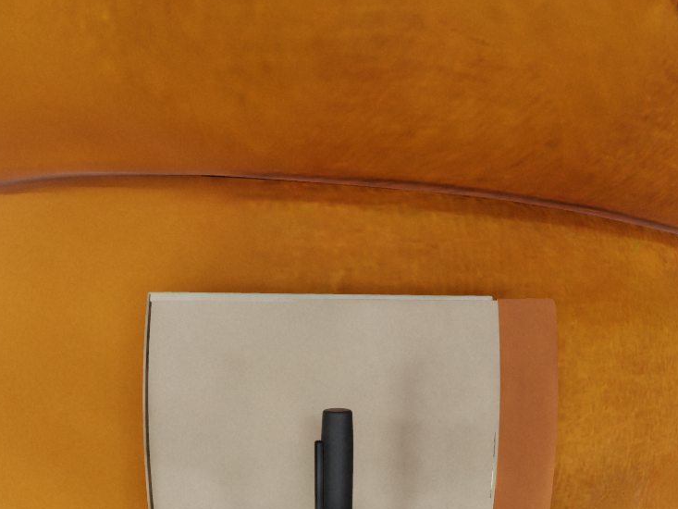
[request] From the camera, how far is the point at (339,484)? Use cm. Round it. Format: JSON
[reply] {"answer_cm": 14}
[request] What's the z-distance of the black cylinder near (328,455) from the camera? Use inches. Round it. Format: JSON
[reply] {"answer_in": 6}
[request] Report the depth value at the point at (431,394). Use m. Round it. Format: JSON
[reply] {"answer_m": 0.22}
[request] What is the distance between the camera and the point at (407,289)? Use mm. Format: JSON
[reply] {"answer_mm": 296}
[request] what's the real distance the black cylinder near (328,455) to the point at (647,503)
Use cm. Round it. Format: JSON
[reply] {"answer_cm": 39}
